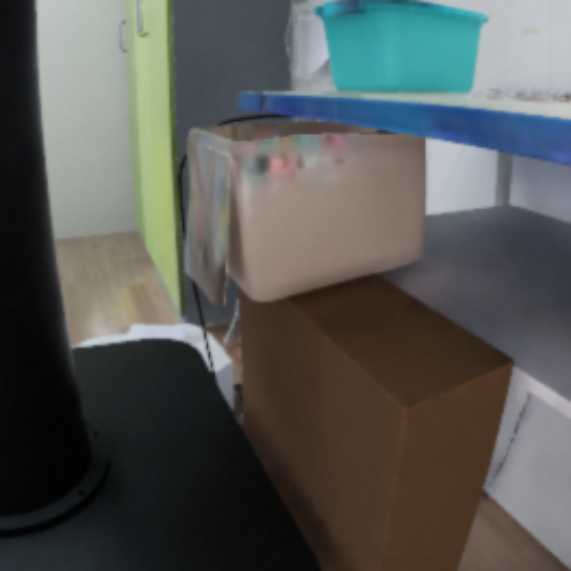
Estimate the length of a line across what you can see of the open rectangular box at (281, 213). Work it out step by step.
True span ≈ 24.0 cm
Edge pixels: (187, 213), (425, 213)
Span in the image = 425 - 187 = 238 px
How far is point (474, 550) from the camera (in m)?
0.752
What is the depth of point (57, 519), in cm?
40.7
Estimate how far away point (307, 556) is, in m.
0.378
